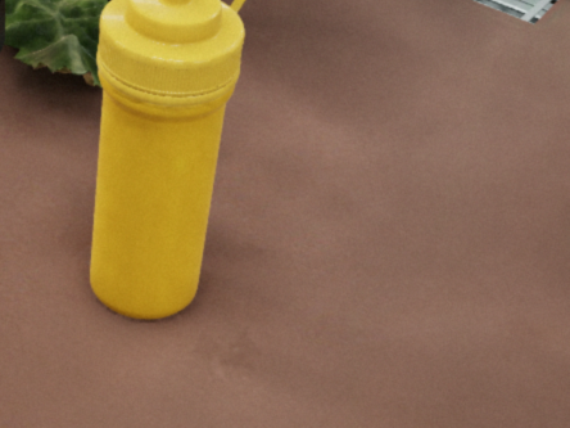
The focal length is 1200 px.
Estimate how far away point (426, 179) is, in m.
0.74
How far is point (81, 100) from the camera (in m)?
0.77
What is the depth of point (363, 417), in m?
0.59
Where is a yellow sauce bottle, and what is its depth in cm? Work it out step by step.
Location: (175, 189)
Opposite edges: (96, 192), (210, 205)
Span in pixels = sqrt((210 - 96)^2 + (205 - 192)^2) = 115 px
Real span: about 5.7 cm
Distance from the camera = focal length * real span / span in pixels = 1200 * 5.7 / 115 = 59.5 cm
